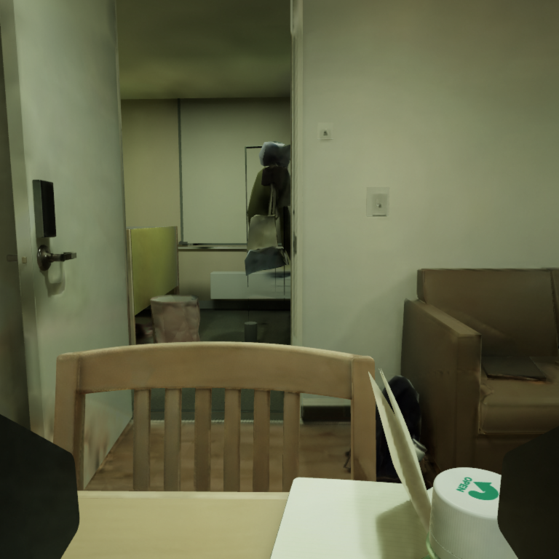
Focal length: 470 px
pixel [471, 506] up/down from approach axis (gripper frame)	down: 54 mm
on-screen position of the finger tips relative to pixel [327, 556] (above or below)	above
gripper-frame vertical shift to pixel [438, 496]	down: 56 mm
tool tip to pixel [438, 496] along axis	77 mm
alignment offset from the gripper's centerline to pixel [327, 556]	right: 40 mm / down: 264 mm
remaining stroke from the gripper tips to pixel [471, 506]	70 mm
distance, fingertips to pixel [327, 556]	394 mm
